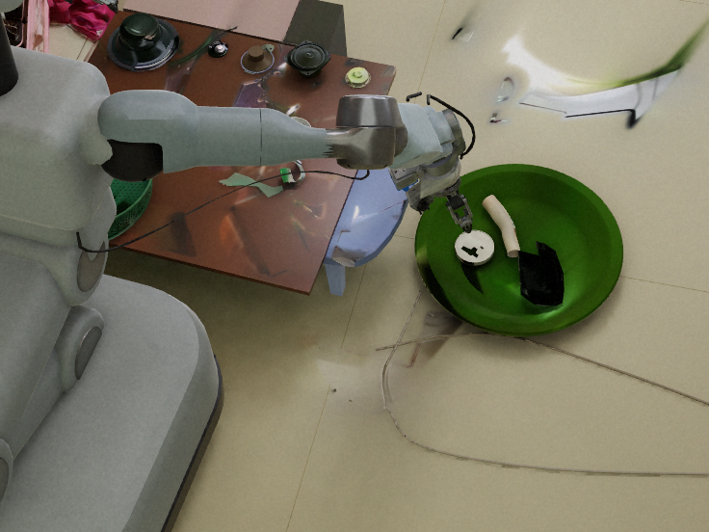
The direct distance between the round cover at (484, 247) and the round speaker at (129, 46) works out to 0.86m.
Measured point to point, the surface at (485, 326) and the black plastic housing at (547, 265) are 0.20m apart.
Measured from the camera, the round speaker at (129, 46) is 2.76m away.
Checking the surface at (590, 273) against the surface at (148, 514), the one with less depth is the surface at (148, 514).
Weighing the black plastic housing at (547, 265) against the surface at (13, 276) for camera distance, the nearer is the surface at (13, 276).
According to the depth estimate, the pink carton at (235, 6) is 2.86m from the camera.
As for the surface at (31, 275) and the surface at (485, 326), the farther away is the surface at (485, 326).
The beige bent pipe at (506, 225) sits 2.68m from the camera.
